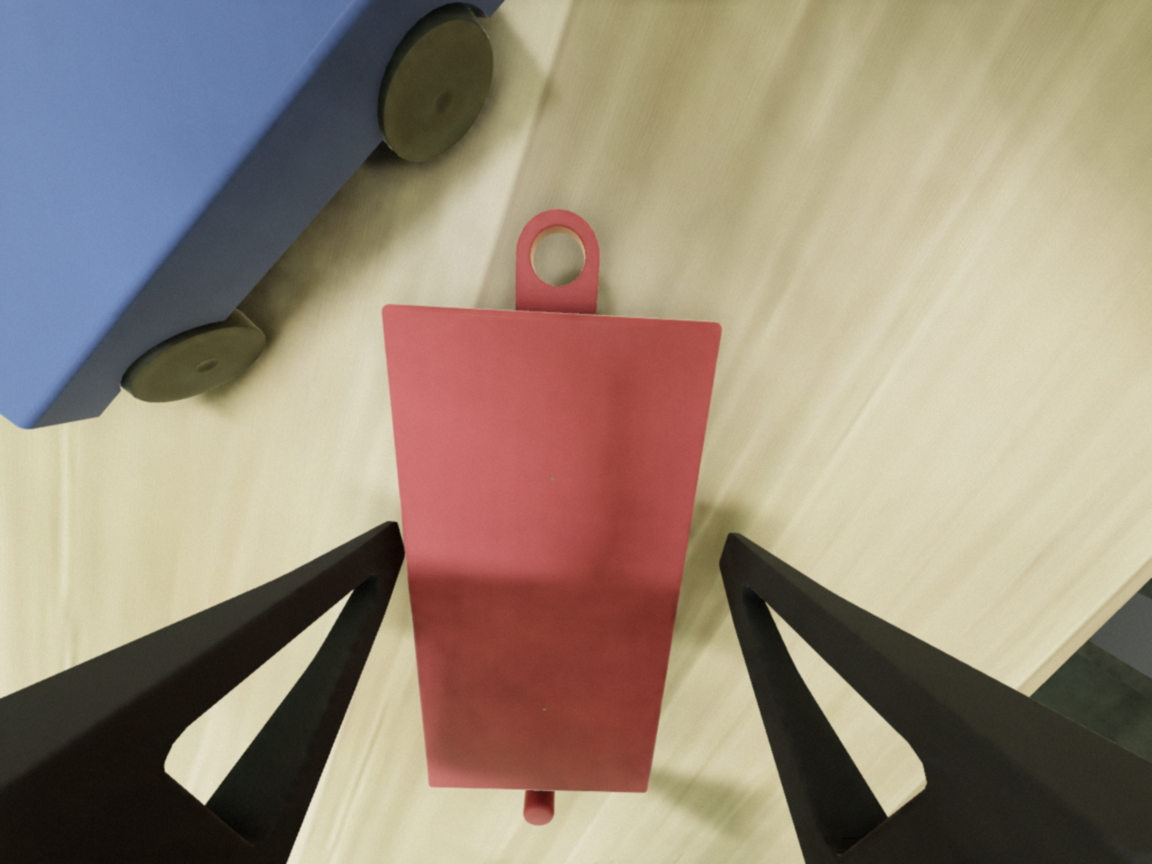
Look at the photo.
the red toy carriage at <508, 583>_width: 2.8 inches
